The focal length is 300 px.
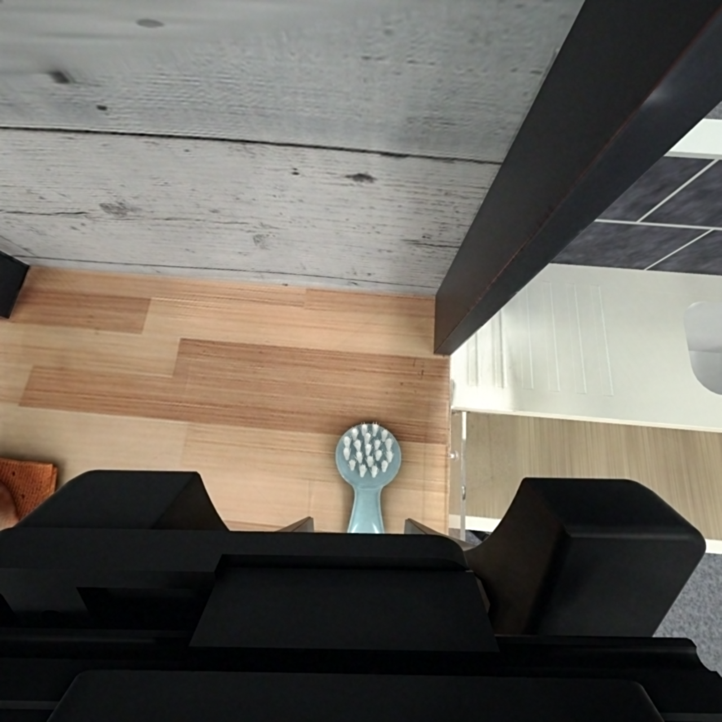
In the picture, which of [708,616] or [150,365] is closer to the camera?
[150,365]

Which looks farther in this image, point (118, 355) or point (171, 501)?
point (118, 355)

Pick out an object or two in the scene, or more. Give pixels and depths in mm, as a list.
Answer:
- light blue brush [373,445]: 197 mm

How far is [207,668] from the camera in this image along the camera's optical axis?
0.096ft

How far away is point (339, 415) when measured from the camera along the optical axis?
0.215 m

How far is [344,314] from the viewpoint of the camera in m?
0.233

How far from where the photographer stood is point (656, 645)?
3.3 centimetres

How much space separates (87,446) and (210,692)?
0.259 m

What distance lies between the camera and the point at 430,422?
21.3 cm

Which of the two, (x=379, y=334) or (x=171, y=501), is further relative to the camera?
(x=379, y=334)

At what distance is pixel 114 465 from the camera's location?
0.207 m

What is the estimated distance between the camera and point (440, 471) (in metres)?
0.205

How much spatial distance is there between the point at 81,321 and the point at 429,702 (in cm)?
30.9

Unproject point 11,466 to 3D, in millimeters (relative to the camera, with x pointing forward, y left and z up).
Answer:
(201, 231, -70)

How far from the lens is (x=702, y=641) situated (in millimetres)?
681

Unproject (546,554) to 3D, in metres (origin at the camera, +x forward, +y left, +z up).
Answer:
(0.043, -0.027, -0.028)

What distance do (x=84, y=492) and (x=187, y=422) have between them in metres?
0.190

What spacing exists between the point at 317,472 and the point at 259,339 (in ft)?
0.347
